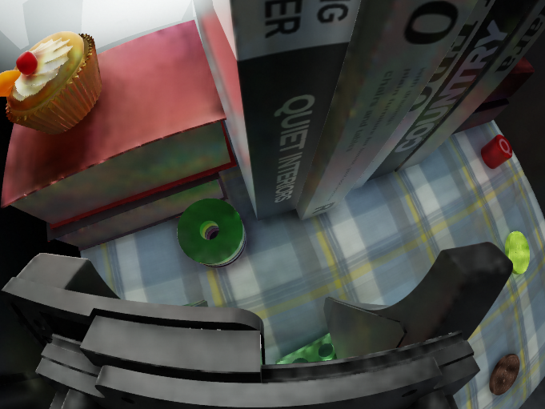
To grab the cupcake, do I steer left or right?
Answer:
Left
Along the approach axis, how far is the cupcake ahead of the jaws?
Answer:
About 0.6 cm
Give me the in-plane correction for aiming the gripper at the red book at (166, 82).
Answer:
Left by 5.5 cm, up by 12.6 cm
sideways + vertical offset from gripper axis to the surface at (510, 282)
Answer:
Right by 25.1 cm, down by 3.3 cm
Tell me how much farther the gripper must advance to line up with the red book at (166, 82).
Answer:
About 3.8 cm
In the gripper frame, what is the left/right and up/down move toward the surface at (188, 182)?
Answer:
Left by 5.0 cm, up by 6.2 cm
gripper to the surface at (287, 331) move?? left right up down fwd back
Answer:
Right by 1.6 cm, down by 3.9 cm, forward by 0.6 cm
